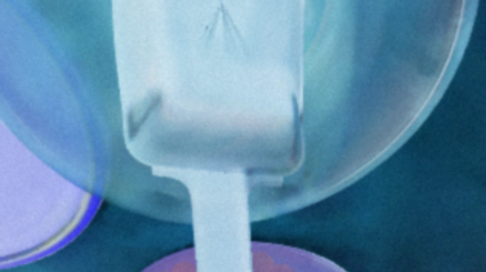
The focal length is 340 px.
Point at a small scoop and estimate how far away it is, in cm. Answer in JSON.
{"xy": [222, 9], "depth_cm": 11.1}
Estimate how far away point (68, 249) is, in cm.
20.3
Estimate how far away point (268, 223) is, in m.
0.191
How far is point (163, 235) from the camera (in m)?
0.197
